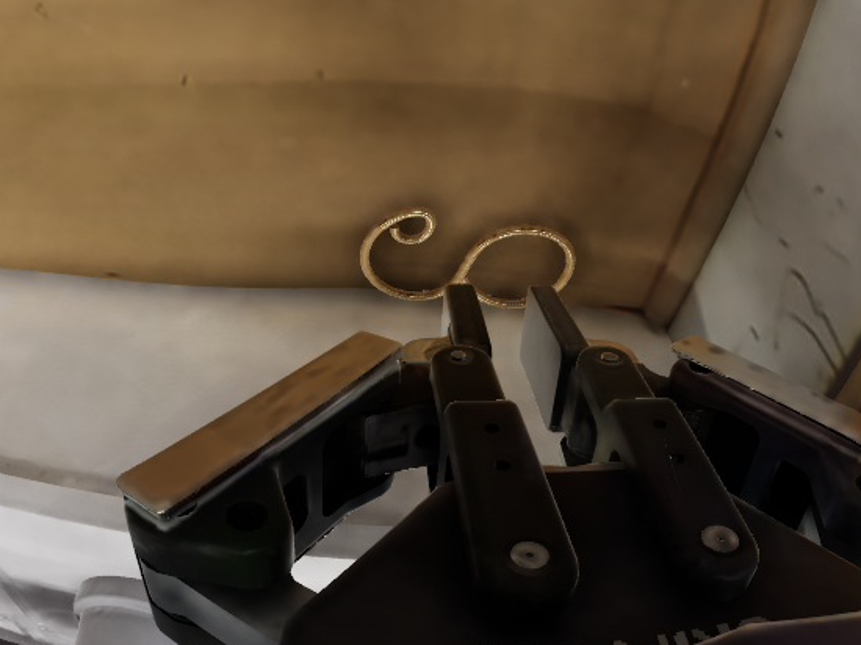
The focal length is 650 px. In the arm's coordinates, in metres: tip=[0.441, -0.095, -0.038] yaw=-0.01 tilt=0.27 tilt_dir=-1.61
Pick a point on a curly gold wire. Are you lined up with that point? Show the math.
Curly gold wire: at (470, 255)
Where the gripper would land: (481, 224)
Gap right in the picture ≈ -0.003 m
Gap up in the picture ≈ -0.008 m
Picture right, in the arm's axes = (cos(yaw), sin(yaw)) = (cos(-0.01), sin(-0.01)) = (1.000, -0.010)
Picture up, in the arm's axes = (-sin(yaw), cos(yaw)) = (0.010, 1.000)
Move = gap right × picture right + gap up × picture up = -0.003 × (1.000, -0.010) + (-0.008) × (0.010, 1.000) = (-0.003, -0.008) m
New position = tip + move = (0.441, -0.095) + (-0.003, -0.008) = (0.438, -0.103) m
Length of the move = √((-0.003)² + (-0.008)²) = 0.009 m
Lined up (within 0.02 m)? 0.009 < 0.02, so yes
